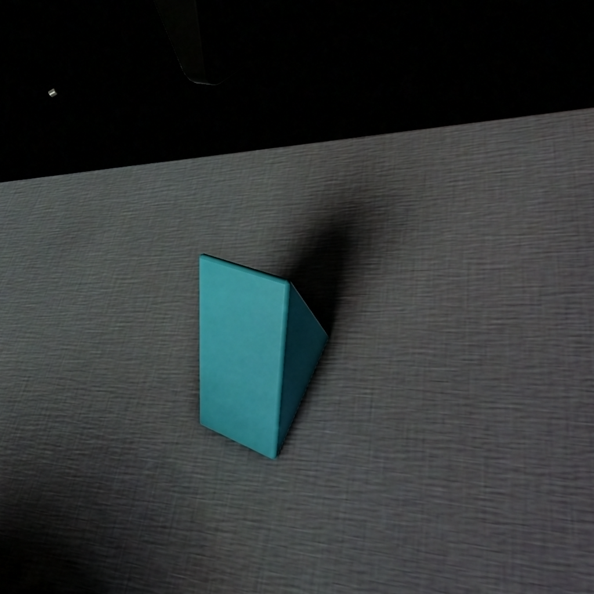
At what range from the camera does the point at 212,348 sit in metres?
0.144

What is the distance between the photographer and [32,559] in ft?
0.522

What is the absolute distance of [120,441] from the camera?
0.166 metres

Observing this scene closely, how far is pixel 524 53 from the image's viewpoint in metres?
0.271

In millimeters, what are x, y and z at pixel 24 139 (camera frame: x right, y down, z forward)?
(-291, -168, 535)

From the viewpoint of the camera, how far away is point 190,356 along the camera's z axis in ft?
0.562

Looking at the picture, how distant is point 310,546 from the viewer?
13.6 centimetres

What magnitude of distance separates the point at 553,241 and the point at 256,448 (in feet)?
0.352

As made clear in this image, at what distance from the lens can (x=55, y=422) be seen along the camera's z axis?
177 mm

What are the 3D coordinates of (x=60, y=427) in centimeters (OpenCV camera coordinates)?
(-8.3, 4.6, 17.6)

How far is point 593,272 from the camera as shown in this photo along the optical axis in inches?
5.59

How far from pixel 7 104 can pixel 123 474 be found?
1.639 ft

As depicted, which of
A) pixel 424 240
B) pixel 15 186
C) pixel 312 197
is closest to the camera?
pixel 424 240

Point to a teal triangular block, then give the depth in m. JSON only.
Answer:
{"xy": [263, 318], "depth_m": 0.131}

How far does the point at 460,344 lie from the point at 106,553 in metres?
0.123

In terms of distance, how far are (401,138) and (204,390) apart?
4.39 inches

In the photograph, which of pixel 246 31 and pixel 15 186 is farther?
pixel 15 186

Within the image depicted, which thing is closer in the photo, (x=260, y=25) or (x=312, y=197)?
(x=260, y=25)
